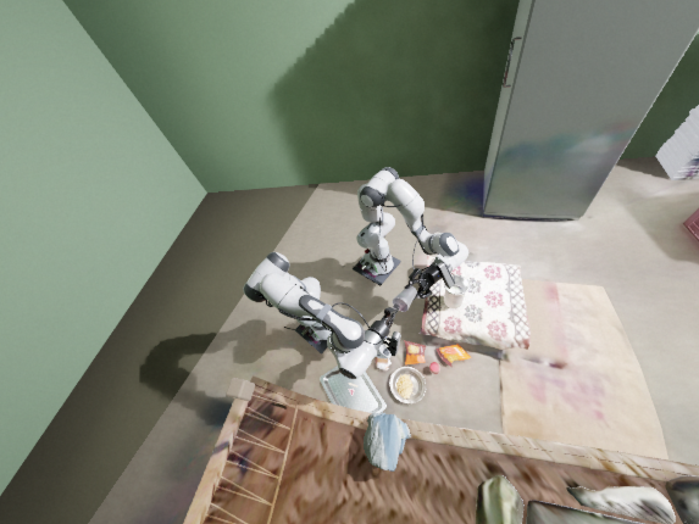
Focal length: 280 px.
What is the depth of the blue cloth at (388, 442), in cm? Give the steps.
True size ≈ 13.9 cm
Endpoints: (366, 431), (403, 449)
Size in pixels = √((403 − 366)² + (449 − 431)²) = 41 px
Depth = focal length × true size ÷ size in pixels = 280 × 13.9 ÷ 41 = 94.9 cm
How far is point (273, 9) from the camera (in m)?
1.70
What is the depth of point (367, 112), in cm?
209.8
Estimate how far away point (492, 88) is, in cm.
182.9
